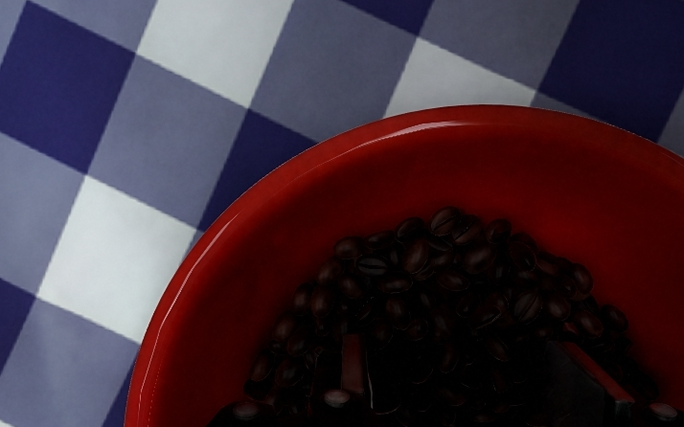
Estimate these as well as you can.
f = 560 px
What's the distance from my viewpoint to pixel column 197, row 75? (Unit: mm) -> 179 mm
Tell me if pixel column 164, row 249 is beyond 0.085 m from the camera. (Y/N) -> Y
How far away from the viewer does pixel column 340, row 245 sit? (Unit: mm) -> 161 mm
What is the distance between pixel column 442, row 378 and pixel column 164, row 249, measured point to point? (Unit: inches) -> 3.8 in
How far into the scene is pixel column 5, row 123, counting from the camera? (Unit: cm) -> 18.2 cm
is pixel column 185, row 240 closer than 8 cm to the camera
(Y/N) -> N
